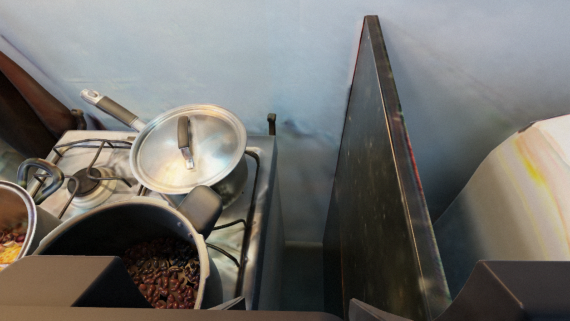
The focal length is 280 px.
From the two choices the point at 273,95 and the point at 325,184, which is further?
the point at 325,184

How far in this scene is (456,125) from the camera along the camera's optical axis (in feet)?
2.222

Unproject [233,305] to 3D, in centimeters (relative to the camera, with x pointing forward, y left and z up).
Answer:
(12.4, 2.2, -6.3)

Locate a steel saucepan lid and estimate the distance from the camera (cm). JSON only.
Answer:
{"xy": [169, 145], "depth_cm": 44.5}

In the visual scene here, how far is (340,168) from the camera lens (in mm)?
771

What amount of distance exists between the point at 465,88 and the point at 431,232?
1.526 feet

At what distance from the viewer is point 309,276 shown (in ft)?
4.228

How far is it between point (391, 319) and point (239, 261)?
41.7 cm

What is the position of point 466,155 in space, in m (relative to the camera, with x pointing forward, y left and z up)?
(0.765, -0.489, 0.014)

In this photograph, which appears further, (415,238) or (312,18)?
(312,18)

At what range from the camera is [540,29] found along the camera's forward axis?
48.1 centimetres

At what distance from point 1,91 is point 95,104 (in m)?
0.245

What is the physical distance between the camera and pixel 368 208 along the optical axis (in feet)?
1.403

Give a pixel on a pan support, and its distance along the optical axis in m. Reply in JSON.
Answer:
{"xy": [59, 155], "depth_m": 0.625}

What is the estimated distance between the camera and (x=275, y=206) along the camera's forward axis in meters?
0.723

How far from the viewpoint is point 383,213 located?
347 millimetres

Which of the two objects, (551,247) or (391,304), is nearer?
(391,304)

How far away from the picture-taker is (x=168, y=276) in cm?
41.0

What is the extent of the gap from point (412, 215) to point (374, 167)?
140mm

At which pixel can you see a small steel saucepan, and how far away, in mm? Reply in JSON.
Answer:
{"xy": [109, 103], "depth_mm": 508}
